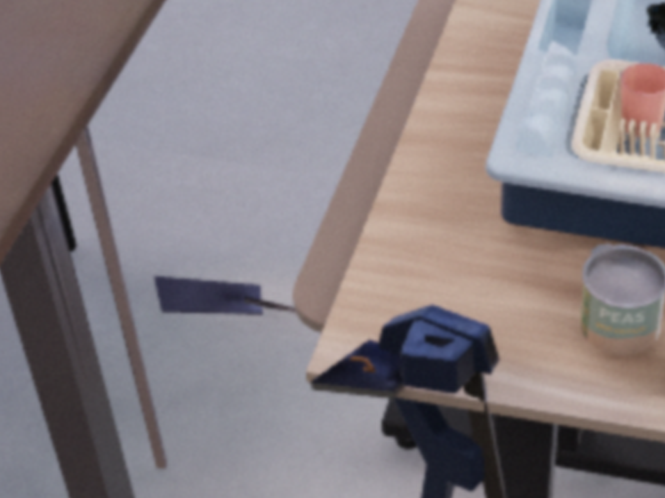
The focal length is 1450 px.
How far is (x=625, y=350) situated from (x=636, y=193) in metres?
0.123

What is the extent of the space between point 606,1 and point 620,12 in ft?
0.074

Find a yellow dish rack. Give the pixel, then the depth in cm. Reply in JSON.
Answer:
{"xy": [599, 142], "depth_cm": 120.1}

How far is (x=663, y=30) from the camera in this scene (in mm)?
1246

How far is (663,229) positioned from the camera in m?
1.160

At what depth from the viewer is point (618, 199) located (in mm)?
1117

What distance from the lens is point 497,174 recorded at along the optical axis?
1.139m

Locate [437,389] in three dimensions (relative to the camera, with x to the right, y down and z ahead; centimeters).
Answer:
(7.6, 10.1, 104.1)

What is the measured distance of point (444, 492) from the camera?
1.166m

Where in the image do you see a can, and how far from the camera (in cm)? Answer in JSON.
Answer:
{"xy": [618, 325], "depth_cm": 107.7}

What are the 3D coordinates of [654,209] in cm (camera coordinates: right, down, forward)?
(25.8, -3.3, 114.5)

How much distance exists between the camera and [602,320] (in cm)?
108.2

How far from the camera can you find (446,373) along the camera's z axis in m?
1.026

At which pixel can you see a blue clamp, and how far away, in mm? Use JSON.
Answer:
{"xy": [451, 458], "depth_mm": 1126}

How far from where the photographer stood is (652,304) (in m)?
1.067

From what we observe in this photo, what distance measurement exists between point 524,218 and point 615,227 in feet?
0.252

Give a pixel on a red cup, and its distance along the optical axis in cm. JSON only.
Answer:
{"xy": [636, 90], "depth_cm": 121.1}
